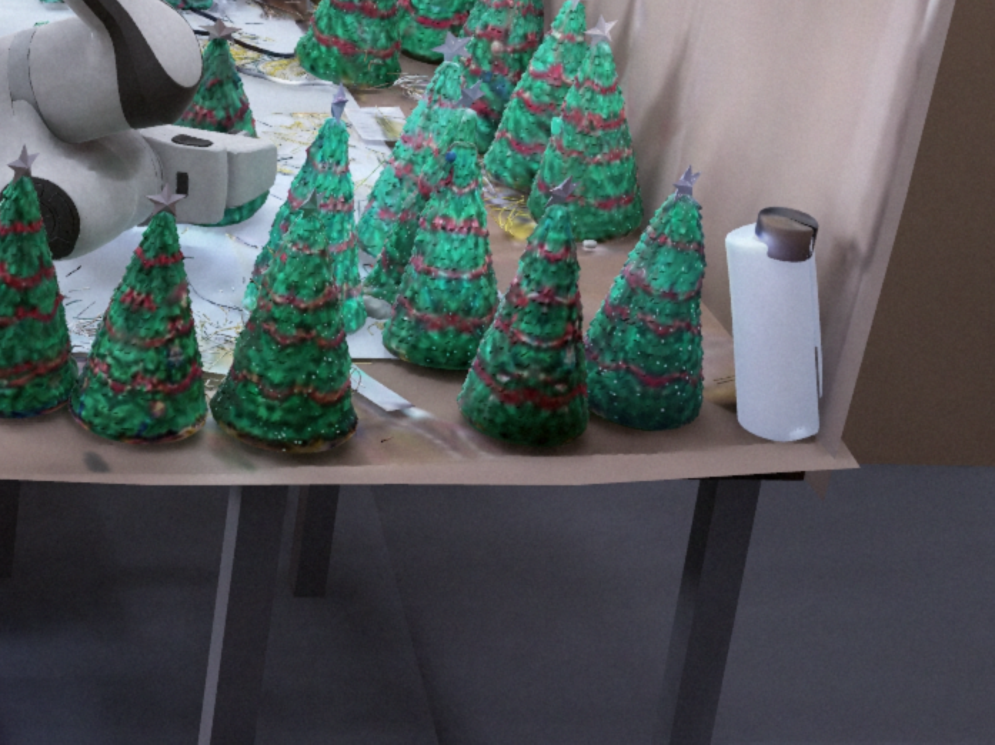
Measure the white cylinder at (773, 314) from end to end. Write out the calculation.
Actual span ≈ 18.4 cm
Edges: (771, 207), (776, 440)
Span in pixels = √((776 - 771)² + (440 - 207)²) = 233 px
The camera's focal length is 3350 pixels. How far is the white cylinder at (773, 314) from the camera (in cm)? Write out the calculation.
Depth = focal length · actual span / span in pixels = 3350 · 18.4 / 233 = 264.5 cm
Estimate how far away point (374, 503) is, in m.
4.085
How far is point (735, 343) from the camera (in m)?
2.578
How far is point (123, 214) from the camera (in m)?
2.595
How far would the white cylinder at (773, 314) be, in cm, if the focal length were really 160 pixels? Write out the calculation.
Depth = focal length · actual span / span in pixels = 160 · 18.4 / 233 = 12.6 cm
